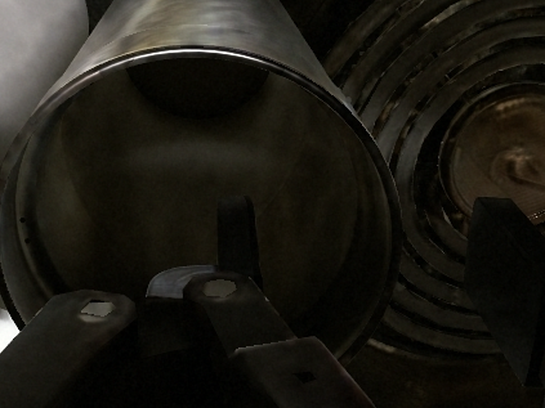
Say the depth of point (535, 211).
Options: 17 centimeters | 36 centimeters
36 centimeters
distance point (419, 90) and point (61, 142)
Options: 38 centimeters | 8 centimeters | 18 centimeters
18 centimeters
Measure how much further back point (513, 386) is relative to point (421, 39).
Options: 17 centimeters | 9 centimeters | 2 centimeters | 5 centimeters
9 centimeters
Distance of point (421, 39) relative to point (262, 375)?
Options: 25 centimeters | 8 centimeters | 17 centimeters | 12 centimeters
25 centimeters
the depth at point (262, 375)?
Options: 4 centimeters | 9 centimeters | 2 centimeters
9 centimeters
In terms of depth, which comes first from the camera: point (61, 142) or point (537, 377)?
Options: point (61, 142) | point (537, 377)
point (537, 377)
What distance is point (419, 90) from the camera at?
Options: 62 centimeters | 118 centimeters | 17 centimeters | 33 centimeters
33 centimeters
